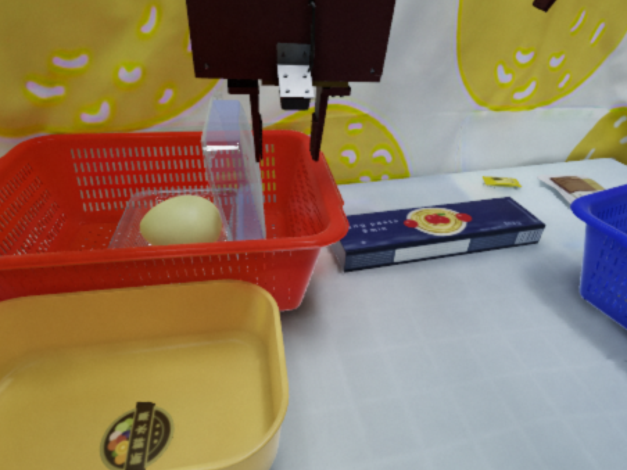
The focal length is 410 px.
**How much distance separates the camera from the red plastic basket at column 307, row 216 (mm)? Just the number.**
444

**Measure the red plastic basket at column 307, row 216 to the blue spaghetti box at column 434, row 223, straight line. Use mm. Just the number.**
168

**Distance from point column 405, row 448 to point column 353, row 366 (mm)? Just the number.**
81

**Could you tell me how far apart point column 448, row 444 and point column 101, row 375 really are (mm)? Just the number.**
288

